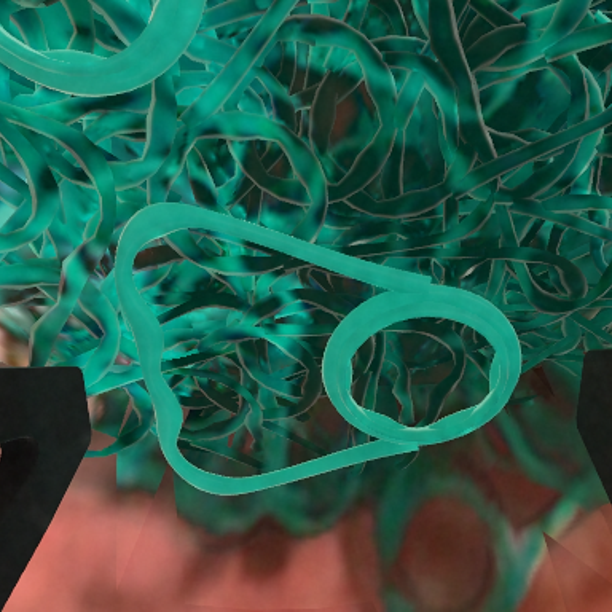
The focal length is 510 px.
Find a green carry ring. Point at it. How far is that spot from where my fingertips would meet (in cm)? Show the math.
Where the fingertips would meet: at (332, 395), depth ≈ 9.0 cm
Green carry ring: at (149, 223), depth ≈ 7.1 cm
Forward = object depth - fingertip depth = 7.1 - 9.0 = -1.9 cm
Right of the fingertips ≈ -2.5 cm
Down from the fingertips ≈ -2.7 cm
Straight-line distance = √(forward² + right² + down²) = √((-1.9)² + (-2.5)² + (-2.7)²) = 4.1 cm
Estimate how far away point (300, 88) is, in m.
0.107
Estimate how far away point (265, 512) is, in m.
0.132
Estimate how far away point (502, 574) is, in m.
0.135
